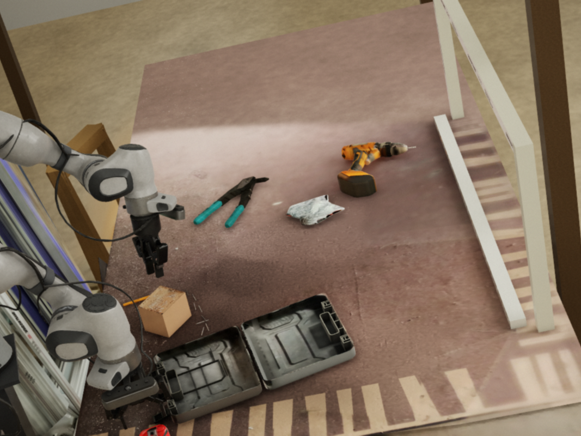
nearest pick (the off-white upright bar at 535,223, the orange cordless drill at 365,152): the off-white upright bar
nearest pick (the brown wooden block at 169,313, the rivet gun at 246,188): the brown wooden block
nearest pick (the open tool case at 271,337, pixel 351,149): the open tool case at 271,337
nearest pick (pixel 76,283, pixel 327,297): pixel 76,283
